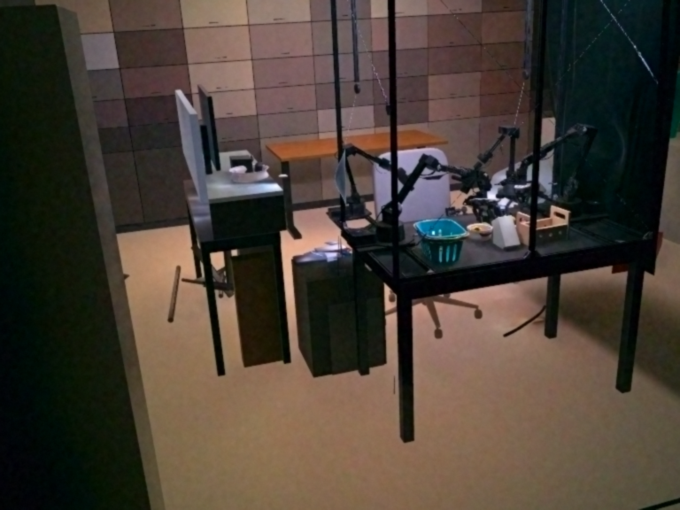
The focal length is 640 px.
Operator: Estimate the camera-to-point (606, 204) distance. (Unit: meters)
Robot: About 3.18 m.
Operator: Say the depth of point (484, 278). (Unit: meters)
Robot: About 2.67 m.
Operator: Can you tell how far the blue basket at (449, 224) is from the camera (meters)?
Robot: About 2.86 m.
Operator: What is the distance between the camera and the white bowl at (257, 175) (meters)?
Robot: About 3.38 m.
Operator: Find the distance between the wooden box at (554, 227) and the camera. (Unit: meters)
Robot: About 2.86 m.
